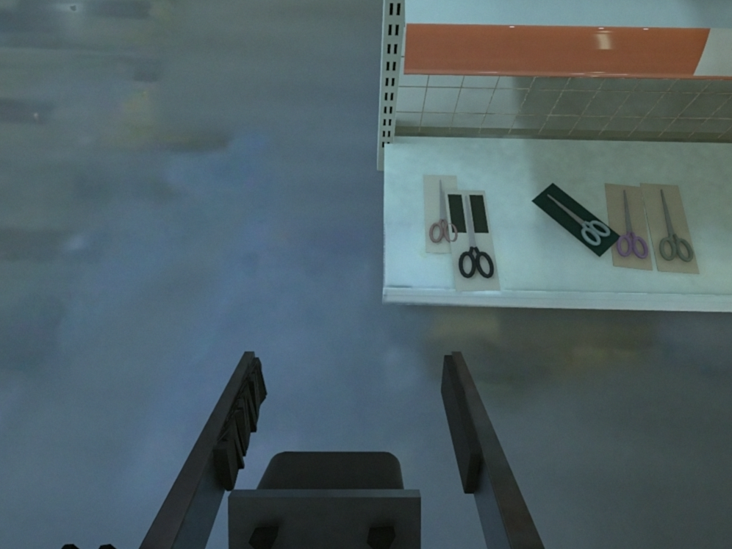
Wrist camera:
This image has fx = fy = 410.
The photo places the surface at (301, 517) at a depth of 5.8 cm.
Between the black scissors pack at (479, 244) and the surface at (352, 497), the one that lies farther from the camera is the black scissors pack at (479, 244).
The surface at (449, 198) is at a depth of 81.4 cm.
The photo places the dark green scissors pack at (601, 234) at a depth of 78.1 cm.
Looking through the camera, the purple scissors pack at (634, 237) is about 78.2 cm away.
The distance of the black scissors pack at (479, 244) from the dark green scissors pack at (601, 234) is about 23.3 cm.
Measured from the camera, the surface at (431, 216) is 80.7 cm away.
